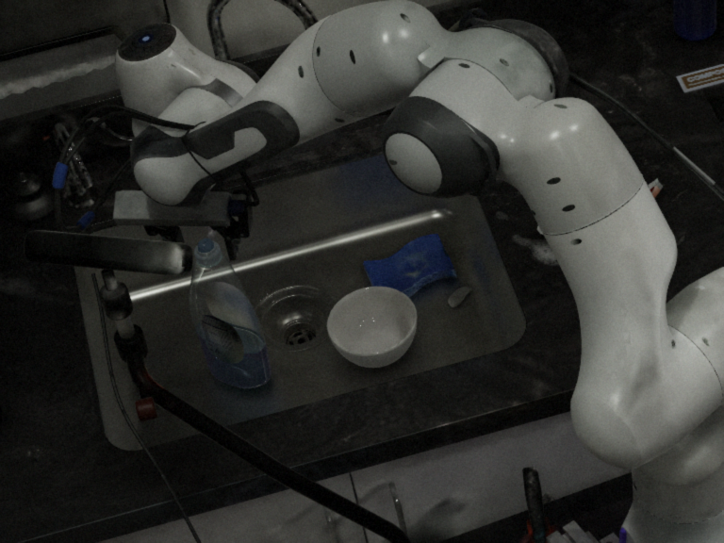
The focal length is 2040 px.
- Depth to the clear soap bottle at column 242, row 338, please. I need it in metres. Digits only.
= 2.58
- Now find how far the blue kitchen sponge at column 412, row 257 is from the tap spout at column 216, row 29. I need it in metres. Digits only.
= 0.42
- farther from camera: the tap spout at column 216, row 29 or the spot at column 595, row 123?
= tap spout at column 216, row 29
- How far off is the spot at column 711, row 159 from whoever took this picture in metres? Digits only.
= 2.61
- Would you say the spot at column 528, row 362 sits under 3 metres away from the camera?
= Yes
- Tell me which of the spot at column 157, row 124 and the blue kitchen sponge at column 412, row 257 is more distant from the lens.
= blue kitchen sponge at column 412, row 257
